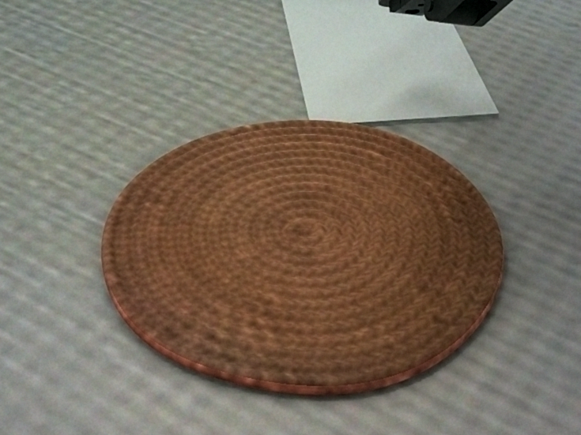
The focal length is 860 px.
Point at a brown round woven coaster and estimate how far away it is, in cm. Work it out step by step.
Pixel: (281, 268)
Endpoints: (101, 257), (503, 257)
Span in pixels = 503 - 101 = 402 px
Actual span ~ 15.5 cm
Depth = focal length * actual span / span in pixels = 860 * 15.5 / 402 = 33.2 cm
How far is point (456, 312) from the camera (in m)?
0.316
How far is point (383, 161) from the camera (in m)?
0.379
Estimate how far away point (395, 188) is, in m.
0.366
